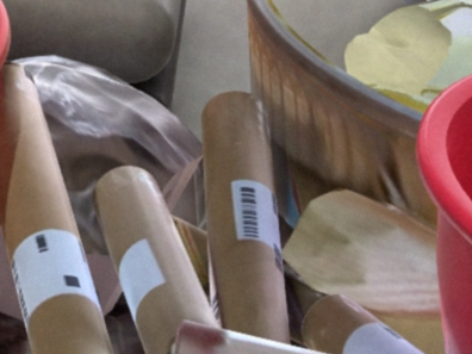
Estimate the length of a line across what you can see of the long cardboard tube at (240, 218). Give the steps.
Actual size ≈ 5.4 cm
Endpoints: (206, 222), (277, 215)
Size in pixels = √((277 − 206)² + (222 − 215)²) = 71 px
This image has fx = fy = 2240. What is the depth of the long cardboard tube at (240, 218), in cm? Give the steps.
Distance = focal length × actual size ÷ size in pixels = 2240 × 5.4 ÷ 71 = 170.4 cm
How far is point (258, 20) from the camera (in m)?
1.861
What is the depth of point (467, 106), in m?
1.523
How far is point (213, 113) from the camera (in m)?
1.803
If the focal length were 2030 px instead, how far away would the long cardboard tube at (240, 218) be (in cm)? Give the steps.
Distance = focal length × actual size ÷ size in pixels = 2030 × 5.4 ÷ 71 = 154.4 cm
